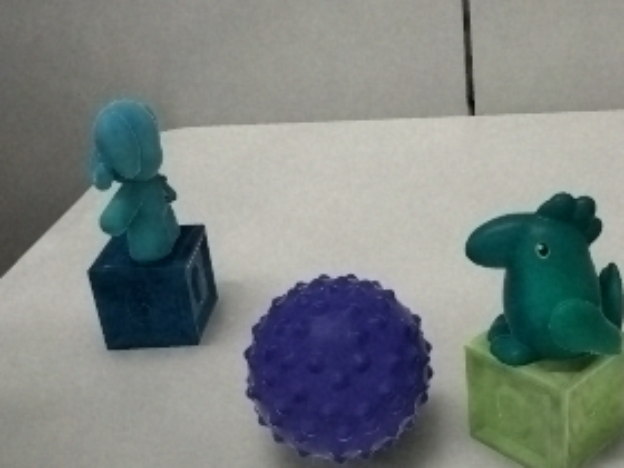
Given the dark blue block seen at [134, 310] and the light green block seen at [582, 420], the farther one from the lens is the dark blue block.
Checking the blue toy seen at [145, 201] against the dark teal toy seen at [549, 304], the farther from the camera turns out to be the blue toy.
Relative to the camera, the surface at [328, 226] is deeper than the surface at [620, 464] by 27cm.
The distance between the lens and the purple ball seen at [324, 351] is 39cm.
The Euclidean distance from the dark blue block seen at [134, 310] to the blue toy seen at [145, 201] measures 6cm.
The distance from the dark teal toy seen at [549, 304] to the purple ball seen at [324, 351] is 10cm.
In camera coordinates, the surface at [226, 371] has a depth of 51cm.
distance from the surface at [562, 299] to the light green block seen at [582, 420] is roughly 6cm
